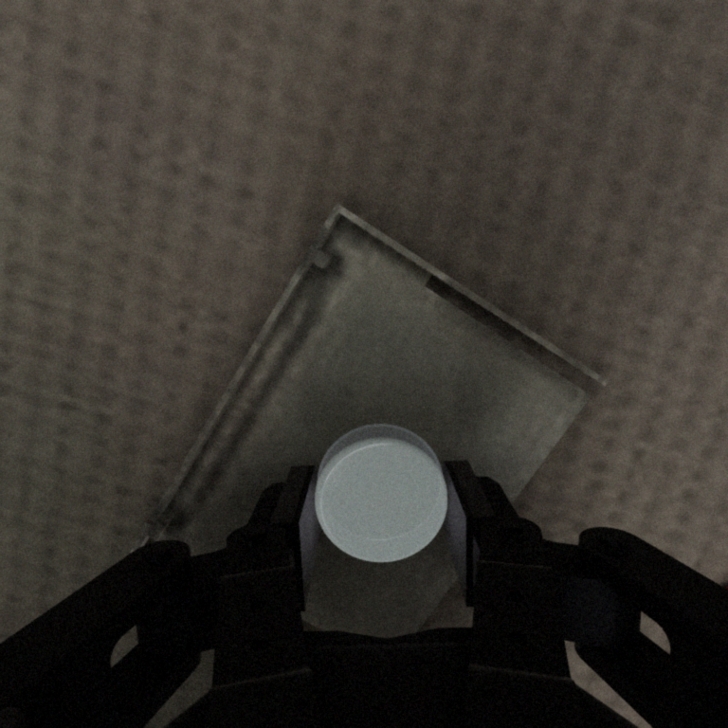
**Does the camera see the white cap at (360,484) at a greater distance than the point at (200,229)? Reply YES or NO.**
NO.

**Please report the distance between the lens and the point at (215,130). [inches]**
6.5in.

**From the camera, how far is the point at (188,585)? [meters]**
0.103m.

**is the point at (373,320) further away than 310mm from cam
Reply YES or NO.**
NO.

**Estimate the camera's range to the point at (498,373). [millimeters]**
176mm.

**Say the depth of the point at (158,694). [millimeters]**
98mm.

